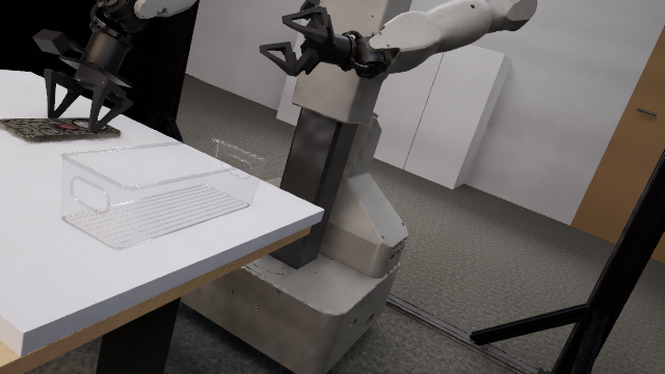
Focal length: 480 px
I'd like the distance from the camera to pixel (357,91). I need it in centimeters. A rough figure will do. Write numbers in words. one hundred thirteen centimetres
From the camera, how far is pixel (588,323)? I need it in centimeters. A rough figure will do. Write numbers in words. one hundred forty-four centimetres
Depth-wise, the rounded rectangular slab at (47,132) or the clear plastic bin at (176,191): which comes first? the clear plastic bin
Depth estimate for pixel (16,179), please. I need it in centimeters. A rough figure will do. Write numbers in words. fifty-seven centimetres
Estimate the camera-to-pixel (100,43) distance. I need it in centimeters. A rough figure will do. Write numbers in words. seventy-seven centimetres
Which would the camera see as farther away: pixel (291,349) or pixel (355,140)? pixel (355,140)
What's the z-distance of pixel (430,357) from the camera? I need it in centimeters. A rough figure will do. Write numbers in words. one hundred fifty-one centimetres
